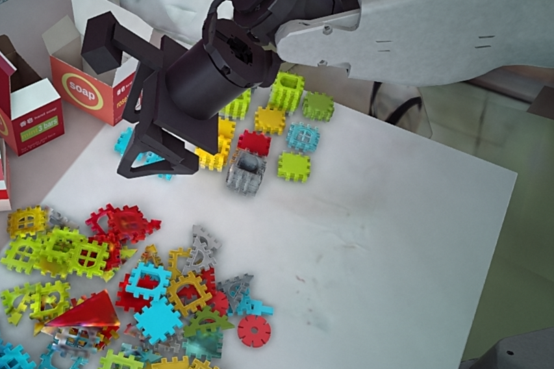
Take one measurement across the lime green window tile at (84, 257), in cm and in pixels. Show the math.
Physical size ≈ 5.2 cm
Edges: (68, 254), (106, 262)
Size in pixels = √((106 − 68)² + (262 − 254)²) = 39 px
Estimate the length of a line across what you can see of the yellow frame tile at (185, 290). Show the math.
Physical size ≈ 5.2 cm
Edges: (178, 277), (197, 310)
Size in pixels = √((197 − 178)² + (310 − 277)²) = 38 px
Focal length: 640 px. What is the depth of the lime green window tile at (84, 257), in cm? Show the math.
Depth = focal length × physical size ÷ size in pixels = 640 × 5.2 ÷ 39 = 85.3 cm
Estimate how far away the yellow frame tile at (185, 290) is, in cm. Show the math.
Depth = focal length × physical size ÷ size in pixels = 640 × 5.2 ÷ 38 = 87.6 cm
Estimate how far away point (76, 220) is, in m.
0.93
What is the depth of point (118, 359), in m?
0.77
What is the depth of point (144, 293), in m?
0.83
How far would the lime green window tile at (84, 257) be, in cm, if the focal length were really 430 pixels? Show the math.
Depth = focal length × physical size ÷ size in pixels = 430 × 5.2 ÷ 39 = 57.3 cm
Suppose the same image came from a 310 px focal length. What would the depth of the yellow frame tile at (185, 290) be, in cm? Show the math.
Depth = focal length × physical size ÷ size in pixels = 310 × 5.2 ÷ 38 = 42.4 cm
